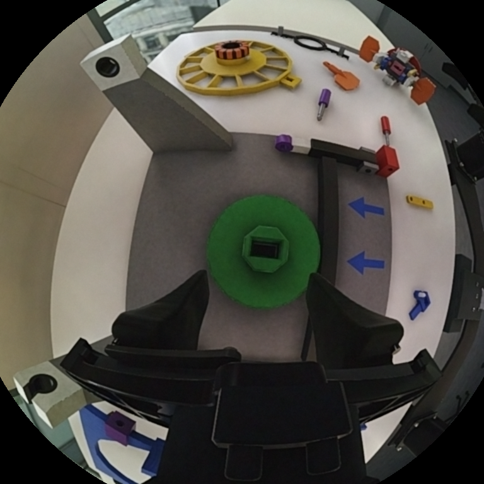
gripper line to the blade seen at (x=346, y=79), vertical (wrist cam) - Up: 27.5 cm
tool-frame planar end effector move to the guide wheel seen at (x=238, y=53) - Left: 2.9 cm, then up: 29.0 cm
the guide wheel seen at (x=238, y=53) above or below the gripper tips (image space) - Above
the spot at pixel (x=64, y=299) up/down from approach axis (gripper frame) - Down: 10.3 cm
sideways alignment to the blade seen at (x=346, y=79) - Right: 17.9 cm
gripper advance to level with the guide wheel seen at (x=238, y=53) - 21.7 cm
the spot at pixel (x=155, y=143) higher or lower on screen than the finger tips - Higher
